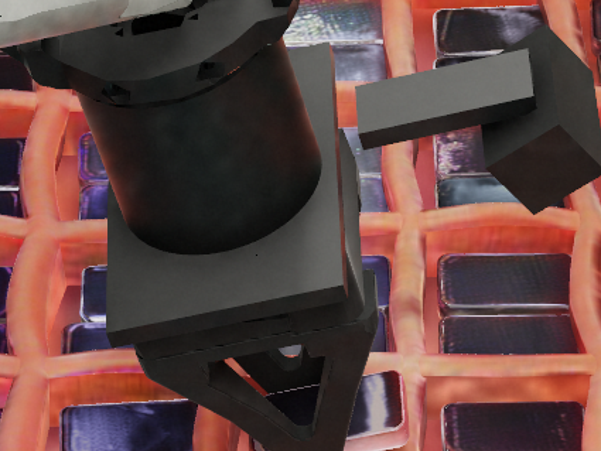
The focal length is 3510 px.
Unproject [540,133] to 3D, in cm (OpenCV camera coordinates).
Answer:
(6.3, -2.4, 93.3)

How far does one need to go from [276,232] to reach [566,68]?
0.298ft

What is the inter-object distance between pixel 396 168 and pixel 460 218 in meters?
0.031

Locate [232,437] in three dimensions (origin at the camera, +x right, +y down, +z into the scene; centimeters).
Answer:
(-2.0, 6.4, 106.1)

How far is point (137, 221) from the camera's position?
0.951m

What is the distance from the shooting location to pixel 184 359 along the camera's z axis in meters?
0.962

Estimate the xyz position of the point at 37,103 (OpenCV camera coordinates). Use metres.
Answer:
(-0.087, -0.040, 1.164)

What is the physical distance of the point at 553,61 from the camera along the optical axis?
0.951m

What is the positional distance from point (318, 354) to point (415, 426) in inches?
3.66

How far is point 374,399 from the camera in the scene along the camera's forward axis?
3.370 ft

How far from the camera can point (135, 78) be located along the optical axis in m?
0.903

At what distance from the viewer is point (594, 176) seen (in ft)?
3.094

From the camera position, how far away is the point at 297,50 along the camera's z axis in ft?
3.286

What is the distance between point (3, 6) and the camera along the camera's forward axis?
78.4cm

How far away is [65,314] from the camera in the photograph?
3.668ft
